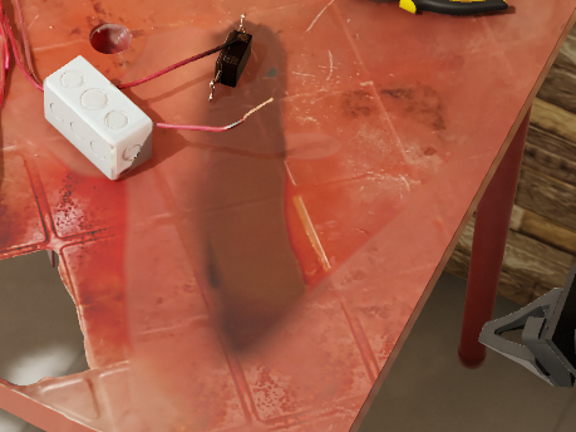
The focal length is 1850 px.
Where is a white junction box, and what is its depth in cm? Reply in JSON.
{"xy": [98, 138], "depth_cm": 172.3}
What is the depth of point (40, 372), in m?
2.468
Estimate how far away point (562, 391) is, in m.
2.502
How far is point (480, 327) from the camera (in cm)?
243.8
